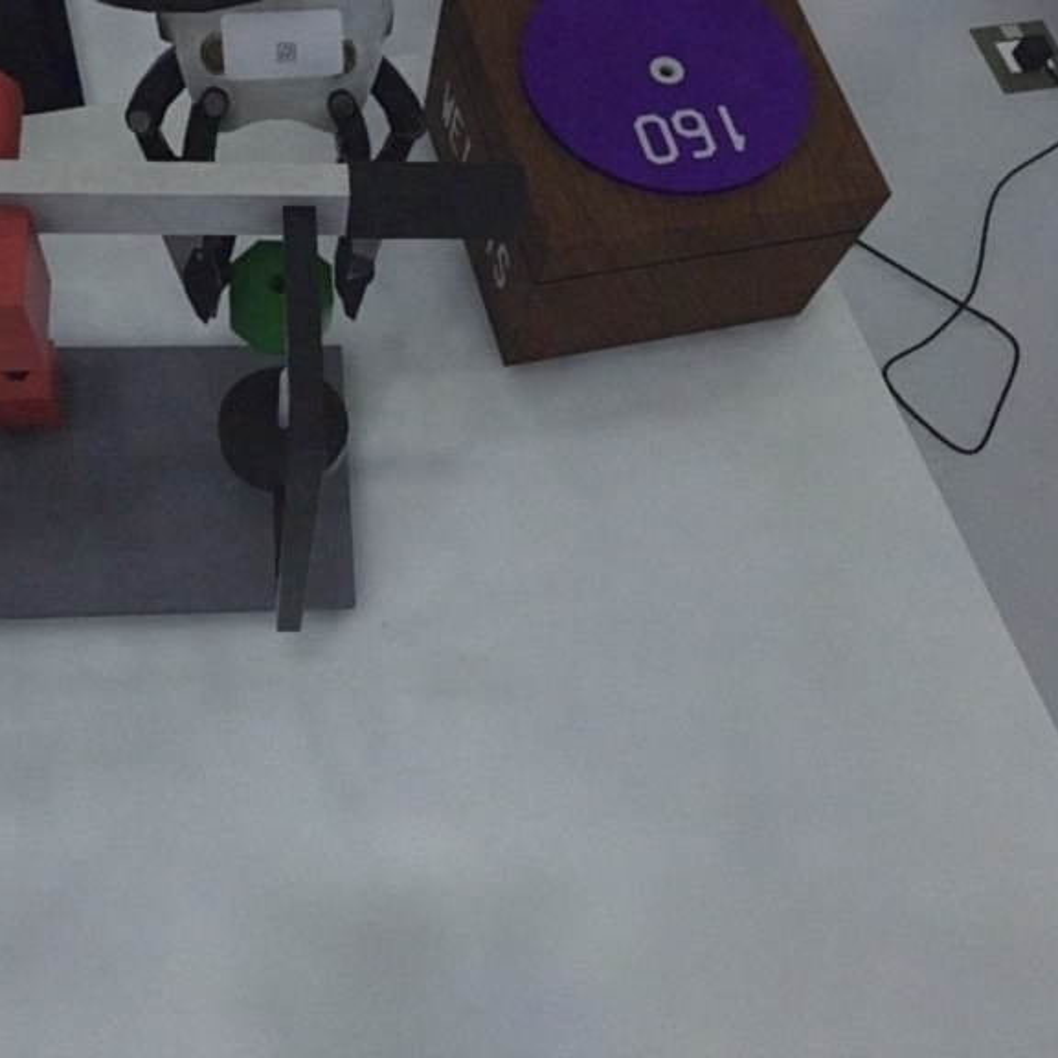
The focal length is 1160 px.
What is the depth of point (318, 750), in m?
0.525
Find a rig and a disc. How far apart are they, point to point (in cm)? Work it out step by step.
Rig: pixel (142, 443), depth ~ 56.3 cm
Disc: pixel (680, 135), depth ~ 53.5 cm
Difference in the image plane ~ 29.0 cm
Depth difference = 56.3 - 53.5 = 2.8 cm
Straight-line distance = sqrt(difference in the image plane**2 + depth difference**2) = sqrt(29.0**2 + 2.8**2) = 29.1 cm
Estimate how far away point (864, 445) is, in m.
0.607
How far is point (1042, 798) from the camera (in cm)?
54.3
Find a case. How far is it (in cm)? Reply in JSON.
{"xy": [779, 248], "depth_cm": 55.8}
